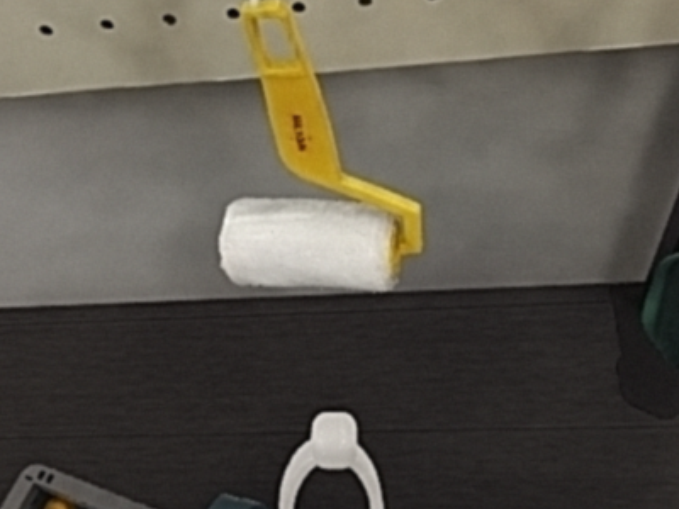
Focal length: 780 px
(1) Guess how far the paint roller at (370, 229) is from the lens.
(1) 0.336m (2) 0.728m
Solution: (1)
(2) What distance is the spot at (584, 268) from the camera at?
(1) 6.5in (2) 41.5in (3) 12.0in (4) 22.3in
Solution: (4)
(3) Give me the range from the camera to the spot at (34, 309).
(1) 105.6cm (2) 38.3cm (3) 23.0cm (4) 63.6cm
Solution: (4)
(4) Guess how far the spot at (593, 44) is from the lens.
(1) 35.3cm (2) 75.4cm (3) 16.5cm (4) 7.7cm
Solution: (1)
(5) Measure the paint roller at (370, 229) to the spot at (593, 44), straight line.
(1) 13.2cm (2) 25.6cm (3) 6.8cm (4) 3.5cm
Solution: (1)
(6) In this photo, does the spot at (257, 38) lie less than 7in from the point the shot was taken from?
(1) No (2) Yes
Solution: (1)
